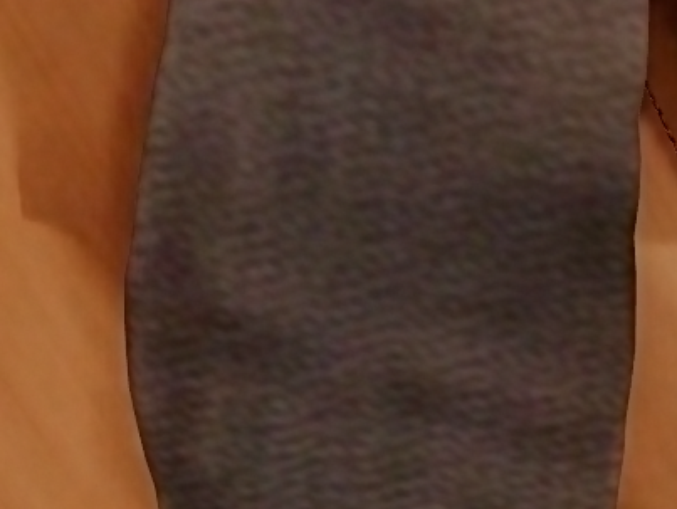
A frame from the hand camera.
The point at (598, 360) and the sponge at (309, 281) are 2 in apart.
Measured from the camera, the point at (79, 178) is 5 in away.
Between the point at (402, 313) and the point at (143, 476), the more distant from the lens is the point at (143, 476).
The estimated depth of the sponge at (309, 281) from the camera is 4 in.
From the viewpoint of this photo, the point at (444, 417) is 4 in away.
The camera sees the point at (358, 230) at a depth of 4 in.
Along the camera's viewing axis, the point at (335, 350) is 4 in out.
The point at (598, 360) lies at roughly 4 in from the camera.
